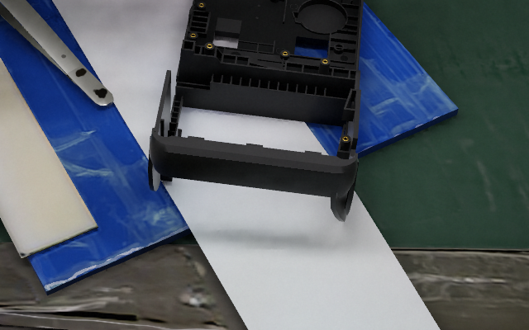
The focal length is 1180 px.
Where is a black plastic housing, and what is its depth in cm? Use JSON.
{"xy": [261, 54], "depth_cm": 50.5}
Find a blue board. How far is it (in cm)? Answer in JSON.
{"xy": [107, 189], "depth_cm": 46.4}
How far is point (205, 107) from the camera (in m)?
0.489
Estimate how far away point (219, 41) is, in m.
0.517
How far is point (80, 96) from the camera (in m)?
0.494
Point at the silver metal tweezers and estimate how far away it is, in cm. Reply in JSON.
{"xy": [30, 21], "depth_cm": 50.8}
